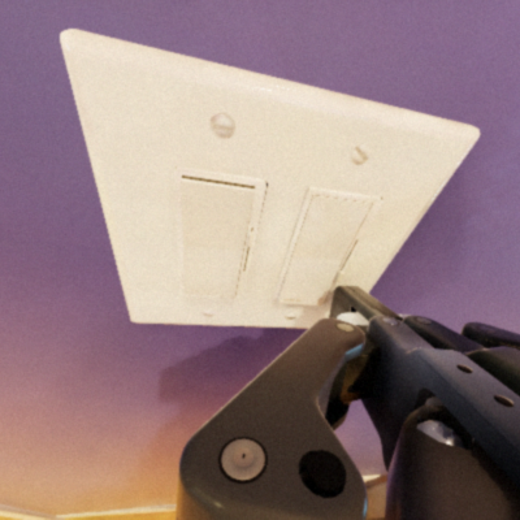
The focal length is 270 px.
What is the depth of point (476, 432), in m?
0.04
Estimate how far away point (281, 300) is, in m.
0.14
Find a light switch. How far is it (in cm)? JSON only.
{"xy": [221, 215], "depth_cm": 9.9}
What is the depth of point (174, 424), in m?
0.29
